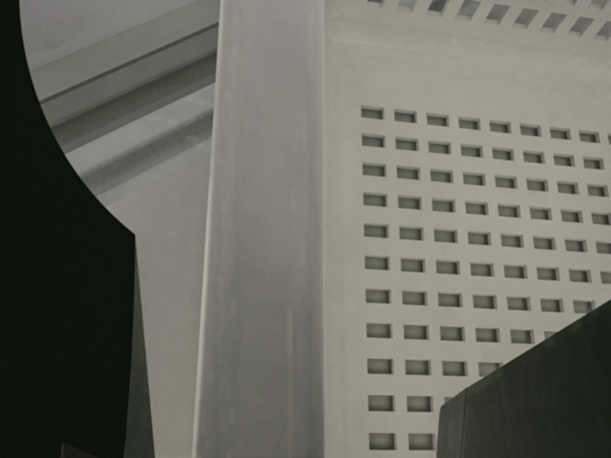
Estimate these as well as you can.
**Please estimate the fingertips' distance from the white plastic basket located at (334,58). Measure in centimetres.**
15.0

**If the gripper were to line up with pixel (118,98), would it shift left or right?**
left

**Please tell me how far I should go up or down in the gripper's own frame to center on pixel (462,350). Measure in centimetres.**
down 3.8

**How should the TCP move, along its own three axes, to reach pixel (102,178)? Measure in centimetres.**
left 6.7; up 0.9; forward 12.8

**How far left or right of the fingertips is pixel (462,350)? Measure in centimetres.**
right 6.0

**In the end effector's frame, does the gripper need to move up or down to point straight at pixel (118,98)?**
up

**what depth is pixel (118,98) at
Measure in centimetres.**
25.2

